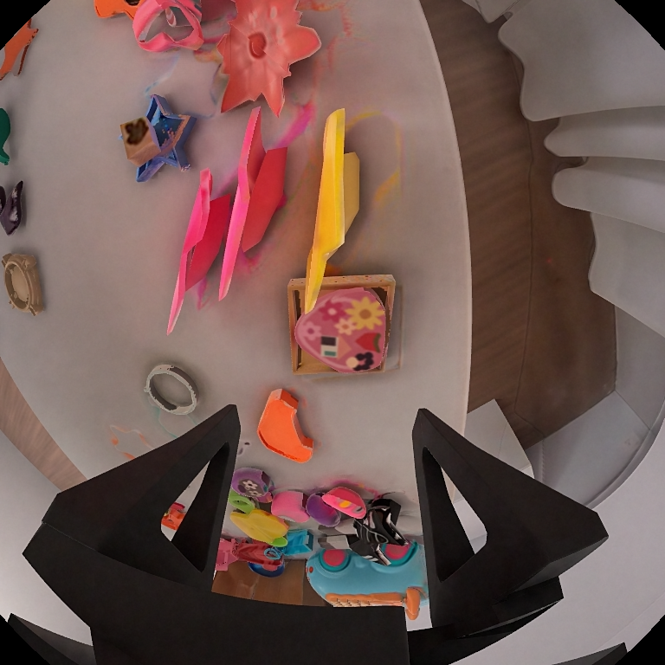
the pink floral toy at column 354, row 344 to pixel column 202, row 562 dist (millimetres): 124
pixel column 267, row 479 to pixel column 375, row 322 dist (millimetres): 182
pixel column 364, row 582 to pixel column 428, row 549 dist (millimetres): 283
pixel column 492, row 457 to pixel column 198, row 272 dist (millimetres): 151
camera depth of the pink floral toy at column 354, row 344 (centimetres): 15.9
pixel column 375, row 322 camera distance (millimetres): 151
